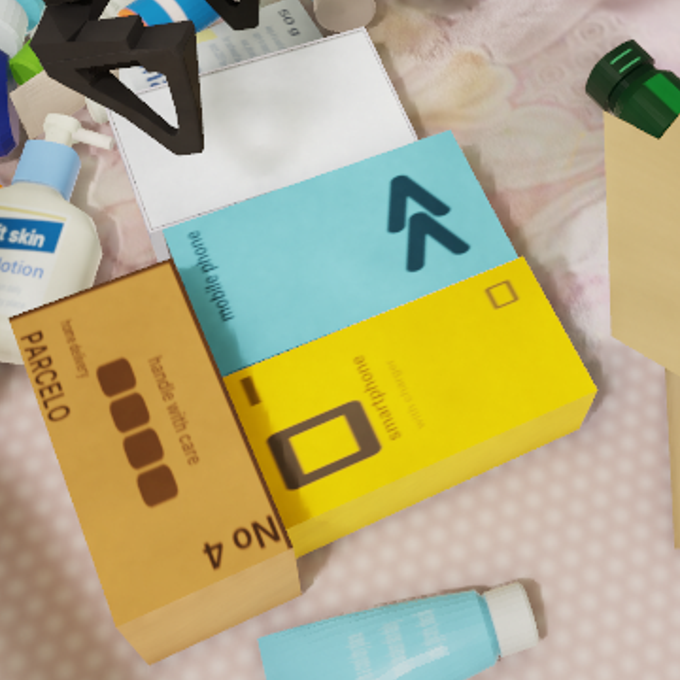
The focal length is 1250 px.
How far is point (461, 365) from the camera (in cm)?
63.9
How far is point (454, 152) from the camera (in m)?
0.701
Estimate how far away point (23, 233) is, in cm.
66.5
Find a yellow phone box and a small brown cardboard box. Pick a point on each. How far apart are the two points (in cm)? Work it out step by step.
Yellow phone box: at (493, 369), depth: about 64.0 cm
Small brown cardboard box: at (172, 418), depth: about 57.3 cm
Difference in the image plane: about 14.8 cm
Depth difference = 64.0 - 57.3 = 6.7 cm
Straight-line distance = sqrt(difference in the image plane^2 + depth difference^2) = sqrt(14.8^2 + 6.7^2) = 16.2 cm
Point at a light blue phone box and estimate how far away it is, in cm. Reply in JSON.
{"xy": [329, 223], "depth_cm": 67.1}
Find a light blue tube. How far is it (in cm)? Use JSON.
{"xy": [399, 667], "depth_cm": 60.0}
